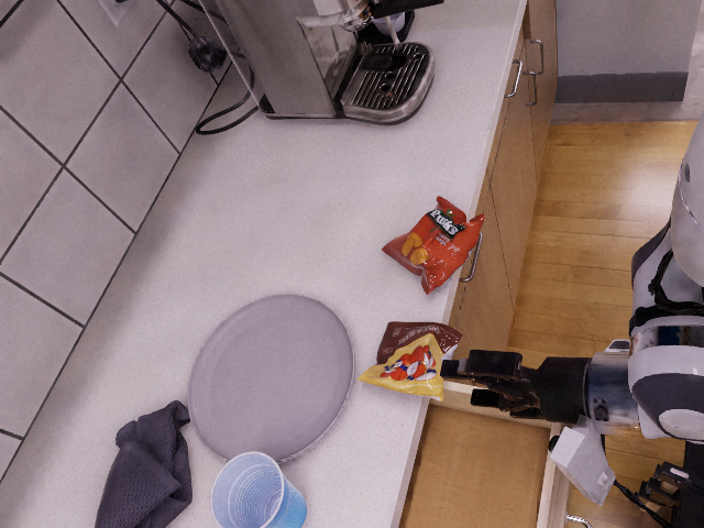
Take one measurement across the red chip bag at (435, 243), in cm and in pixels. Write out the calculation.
True size ≈ 11.8 cm
Opposite edges: (408, 270), (465, 214)
Apparent size = √((465 − 408)² + (270 − 214)²) = 80 px
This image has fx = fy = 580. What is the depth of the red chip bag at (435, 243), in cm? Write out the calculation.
Distance from the camera = focal length × true size ÷ apparent size = 580 × 11.8 ÷ 80 = 85.5 cm
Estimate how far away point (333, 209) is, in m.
1.006
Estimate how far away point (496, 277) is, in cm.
134.4
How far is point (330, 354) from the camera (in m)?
0.853
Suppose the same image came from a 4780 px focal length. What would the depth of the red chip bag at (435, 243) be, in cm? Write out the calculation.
Distance from the camera = focal length × true size ÷ apparent size = 4780 × 11.8 ÷ 80 = 705.0 cm
